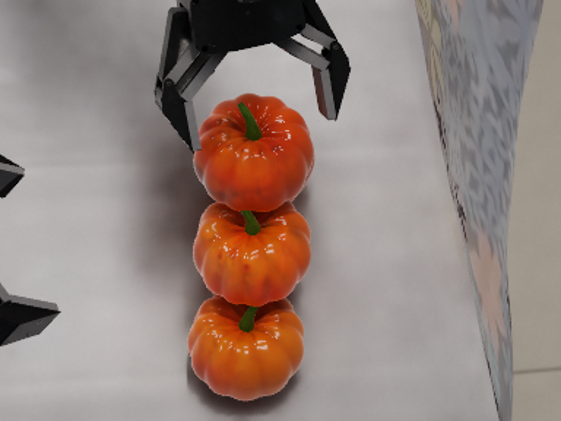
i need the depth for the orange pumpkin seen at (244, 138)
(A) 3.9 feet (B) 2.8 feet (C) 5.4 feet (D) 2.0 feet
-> C
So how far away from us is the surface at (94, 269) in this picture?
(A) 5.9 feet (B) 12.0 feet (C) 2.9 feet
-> A
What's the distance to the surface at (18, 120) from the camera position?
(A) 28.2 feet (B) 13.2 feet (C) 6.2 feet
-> C
